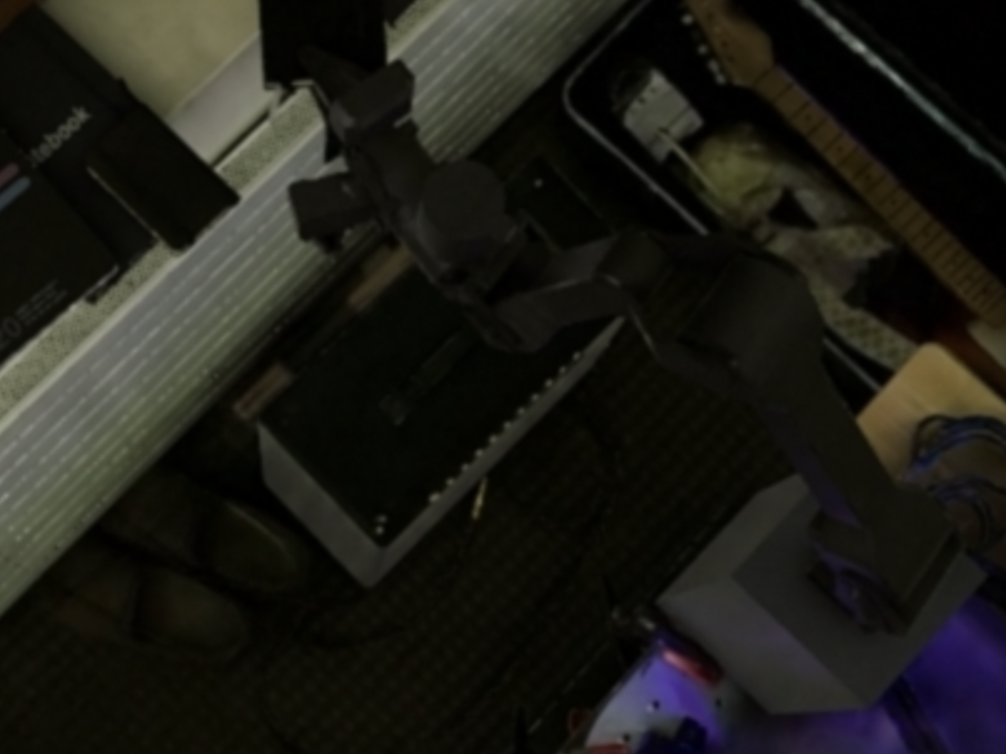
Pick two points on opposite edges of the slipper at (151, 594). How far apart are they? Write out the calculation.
Actual span ≈ 9.7 cm
Edge pixels: (134, 626), (171, 562)
Span in the image = √((171 − 134)² + (626 − 562)²) = 74 px
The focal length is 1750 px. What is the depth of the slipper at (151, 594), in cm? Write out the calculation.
Depth = focal length × actual span / span in the image = 1750 × 9.7 / 74 = 229.4 cm
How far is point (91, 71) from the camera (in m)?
1.365
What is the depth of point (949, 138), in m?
2.448
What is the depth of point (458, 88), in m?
1.934
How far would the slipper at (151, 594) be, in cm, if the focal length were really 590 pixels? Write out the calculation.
Depth = focal length × actual span / span in the image = 590 × 9.7 / 74 = 77.3 cm
